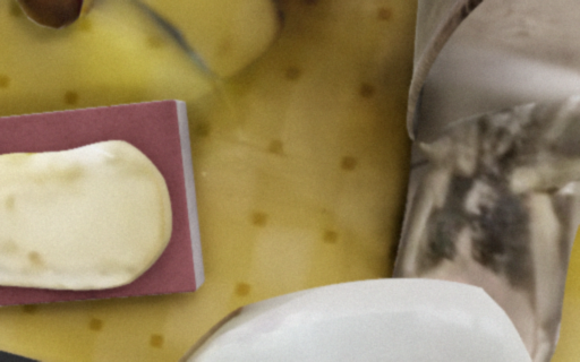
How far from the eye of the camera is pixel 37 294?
19.5cm

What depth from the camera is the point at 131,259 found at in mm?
185

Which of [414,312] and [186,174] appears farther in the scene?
[186,174]

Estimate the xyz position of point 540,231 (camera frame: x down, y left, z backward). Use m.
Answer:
(0.013, -0.067, -0.171)

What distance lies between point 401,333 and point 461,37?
0.374 feet

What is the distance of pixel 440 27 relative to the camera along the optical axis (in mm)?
134

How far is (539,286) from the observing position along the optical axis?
0.579 ft

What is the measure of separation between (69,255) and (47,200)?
1.7 centimetres

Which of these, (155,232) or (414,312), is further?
(155,232)

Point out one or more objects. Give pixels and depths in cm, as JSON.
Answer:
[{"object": "pale cream slab", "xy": [82, 225], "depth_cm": 18.7}]

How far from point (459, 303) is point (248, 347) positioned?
28 mm

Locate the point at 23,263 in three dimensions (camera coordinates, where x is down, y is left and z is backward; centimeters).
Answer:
(2.4, 7.9, -19.0)

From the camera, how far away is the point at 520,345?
0.082 meters

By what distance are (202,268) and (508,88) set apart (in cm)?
10.4

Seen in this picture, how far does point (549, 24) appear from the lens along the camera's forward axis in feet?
0.561

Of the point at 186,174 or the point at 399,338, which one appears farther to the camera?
the point at 186,174

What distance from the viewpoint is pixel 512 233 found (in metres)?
0.174

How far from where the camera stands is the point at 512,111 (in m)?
0.170
